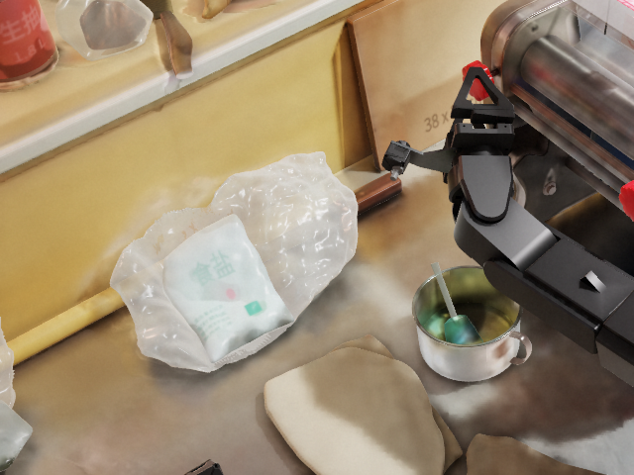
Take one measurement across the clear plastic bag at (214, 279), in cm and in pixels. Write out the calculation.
Physical size ≈ 33.6 cm
Endpoints: (134, 325), (355, 200)
Size in the image = √((355 − 134)² + (325 − 200)²) = 254 px
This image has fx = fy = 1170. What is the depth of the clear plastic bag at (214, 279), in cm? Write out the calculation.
Depth = focal length × physical size / size in the image = 1170 × 33.6 / 254 = 154.8 cm
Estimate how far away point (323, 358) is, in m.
1.45
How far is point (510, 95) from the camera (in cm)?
139.2
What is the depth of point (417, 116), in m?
1.71
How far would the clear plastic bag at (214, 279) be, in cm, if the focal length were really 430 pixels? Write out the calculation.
Depth = focal length × physical size / size in the image = 430 × 33.6 / 254 = 56.9 cm
